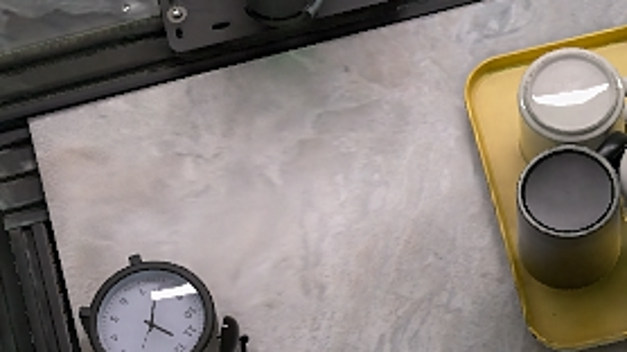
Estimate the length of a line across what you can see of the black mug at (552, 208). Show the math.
True span ≈ 7.8 cm
Edges: (516, 206), (619, 212)
Span in the image = sqrt((619 - 516)^2 + (212 - 206)^2) = 103 px
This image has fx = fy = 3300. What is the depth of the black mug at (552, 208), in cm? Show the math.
Depth = focal length * true span / span in the image = 3300 * 7.8 / 103 = 249.9 cm
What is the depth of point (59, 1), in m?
2.783
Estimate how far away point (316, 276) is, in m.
2.645
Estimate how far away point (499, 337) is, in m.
2.599
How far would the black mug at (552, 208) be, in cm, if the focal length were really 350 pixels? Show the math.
Depth = focal length * true span / span in the image = 350 * 7.8 / 103 = 26.5 cm
